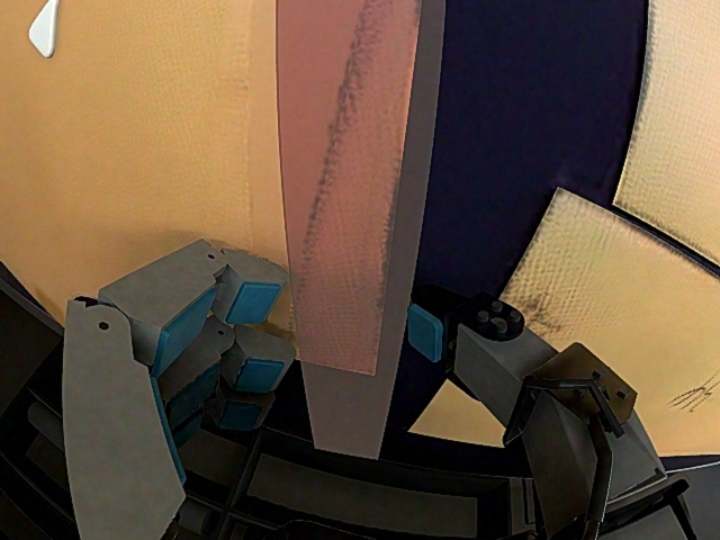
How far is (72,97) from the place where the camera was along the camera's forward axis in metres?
0.118

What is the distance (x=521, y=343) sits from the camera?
9.7 cm

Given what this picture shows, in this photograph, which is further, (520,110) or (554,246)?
(554,246)

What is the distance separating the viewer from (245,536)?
1326 mm

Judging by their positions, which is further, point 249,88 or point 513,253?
point 513,253

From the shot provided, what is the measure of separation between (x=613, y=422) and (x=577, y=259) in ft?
0.298

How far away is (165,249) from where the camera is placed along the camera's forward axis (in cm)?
16.6

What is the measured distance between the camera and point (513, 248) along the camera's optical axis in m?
0.136

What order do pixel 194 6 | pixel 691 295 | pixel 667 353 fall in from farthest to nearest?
pixel 667 353
pixel 691 295
pixel 194 6

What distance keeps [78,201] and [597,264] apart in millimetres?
307

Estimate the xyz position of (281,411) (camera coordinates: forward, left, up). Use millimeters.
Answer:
(251, 65, -118)

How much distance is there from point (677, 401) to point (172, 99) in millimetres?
407

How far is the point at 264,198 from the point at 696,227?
0.703 ft

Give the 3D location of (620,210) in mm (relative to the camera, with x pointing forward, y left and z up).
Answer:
(114, -118, 27)

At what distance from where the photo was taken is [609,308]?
137mm

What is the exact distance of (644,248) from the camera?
115 mm

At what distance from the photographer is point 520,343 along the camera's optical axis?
0.320 feet

